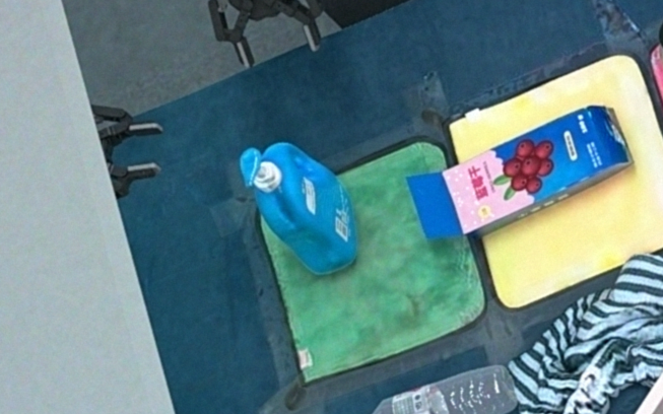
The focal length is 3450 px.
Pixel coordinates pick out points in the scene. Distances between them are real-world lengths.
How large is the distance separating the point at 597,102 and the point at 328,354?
0.49m

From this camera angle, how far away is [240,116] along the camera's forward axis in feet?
15.79

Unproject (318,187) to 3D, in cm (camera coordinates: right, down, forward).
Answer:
(-1.7, -2.6, 456.8)

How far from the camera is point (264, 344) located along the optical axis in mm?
4681

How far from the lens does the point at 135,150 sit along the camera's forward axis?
486.0cm

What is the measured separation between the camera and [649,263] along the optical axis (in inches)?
176.18

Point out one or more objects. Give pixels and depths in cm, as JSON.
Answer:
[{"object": "blue pump bottle", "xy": [302, 191], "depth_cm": 450.6}]

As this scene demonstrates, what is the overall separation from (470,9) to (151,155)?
0.50 metres

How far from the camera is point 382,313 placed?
4624mm

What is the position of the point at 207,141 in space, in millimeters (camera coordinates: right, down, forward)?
(-173, -92, 4820)

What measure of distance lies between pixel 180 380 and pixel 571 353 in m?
0.57

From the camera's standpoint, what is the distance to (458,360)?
4562 millimetres

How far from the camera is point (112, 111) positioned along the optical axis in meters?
4.42

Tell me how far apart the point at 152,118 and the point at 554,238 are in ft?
2.13

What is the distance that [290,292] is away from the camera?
15.376ft
